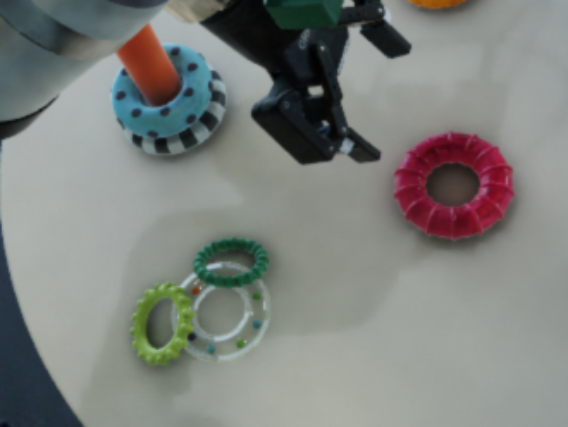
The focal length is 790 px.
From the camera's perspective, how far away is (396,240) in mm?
655

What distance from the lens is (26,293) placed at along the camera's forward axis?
70.6 centimetres

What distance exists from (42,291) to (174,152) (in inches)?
6.83

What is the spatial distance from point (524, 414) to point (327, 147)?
242 millimetres

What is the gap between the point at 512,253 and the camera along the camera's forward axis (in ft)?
2.069

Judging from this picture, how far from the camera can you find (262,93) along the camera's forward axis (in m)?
0.745

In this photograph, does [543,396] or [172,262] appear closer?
[543,396]

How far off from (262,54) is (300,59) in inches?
1.13

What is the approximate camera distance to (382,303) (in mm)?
635

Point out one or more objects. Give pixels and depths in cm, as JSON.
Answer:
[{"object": "red ring", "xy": [475, 159], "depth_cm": 64.5}, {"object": "blue ring", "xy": [147, 128], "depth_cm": 69.6}, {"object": "clear ring rattle", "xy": [260, 300], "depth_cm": 63.4}, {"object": "dark green ring", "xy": [221, 281], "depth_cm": 63.2}]

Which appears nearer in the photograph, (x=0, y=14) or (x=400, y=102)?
(x=0, y=14)

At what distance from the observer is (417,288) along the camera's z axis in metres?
0.634

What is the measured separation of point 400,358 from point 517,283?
108 millimetres

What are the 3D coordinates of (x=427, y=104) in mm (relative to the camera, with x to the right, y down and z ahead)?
(128, -97, 704)

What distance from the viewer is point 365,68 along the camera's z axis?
2.407 ft

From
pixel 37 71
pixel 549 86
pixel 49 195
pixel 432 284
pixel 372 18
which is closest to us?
pixel 37 71

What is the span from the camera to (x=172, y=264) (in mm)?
688

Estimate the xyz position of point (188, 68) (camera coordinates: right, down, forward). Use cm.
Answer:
(-8.7, -13.2, 70.7)
